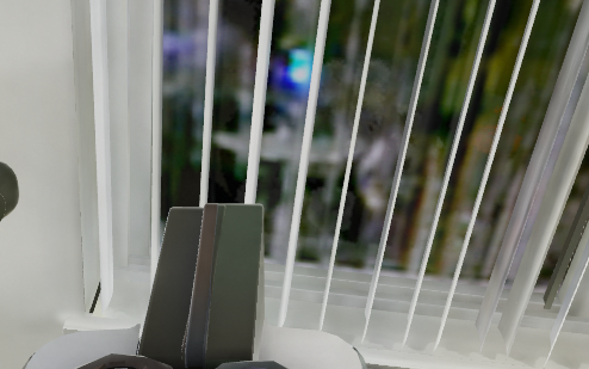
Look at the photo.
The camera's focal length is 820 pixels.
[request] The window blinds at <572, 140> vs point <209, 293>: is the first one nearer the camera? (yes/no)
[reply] No.
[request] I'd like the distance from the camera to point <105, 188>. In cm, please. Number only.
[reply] 135.5
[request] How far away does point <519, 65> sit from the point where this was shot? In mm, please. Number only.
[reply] 1183
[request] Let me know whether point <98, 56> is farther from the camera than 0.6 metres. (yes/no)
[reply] Yes.
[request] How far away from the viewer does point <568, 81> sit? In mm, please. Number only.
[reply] 1242
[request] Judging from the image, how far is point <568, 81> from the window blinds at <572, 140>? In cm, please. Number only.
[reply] 11.5
